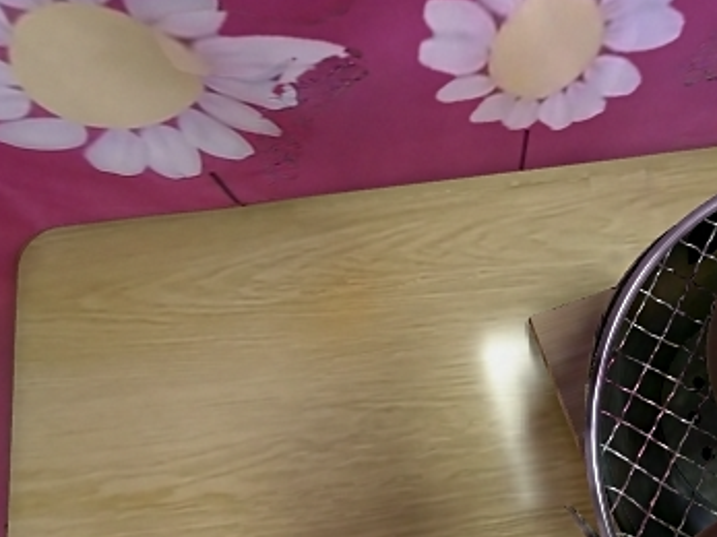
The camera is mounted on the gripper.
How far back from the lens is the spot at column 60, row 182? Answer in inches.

15.8 in

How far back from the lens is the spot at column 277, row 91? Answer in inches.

12.5 in

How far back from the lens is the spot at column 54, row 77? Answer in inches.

11.6 in

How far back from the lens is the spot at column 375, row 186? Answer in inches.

17.4 in

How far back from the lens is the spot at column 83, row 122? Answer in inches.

12.8 in

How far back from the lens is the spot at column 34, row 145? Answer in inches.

13.5 in

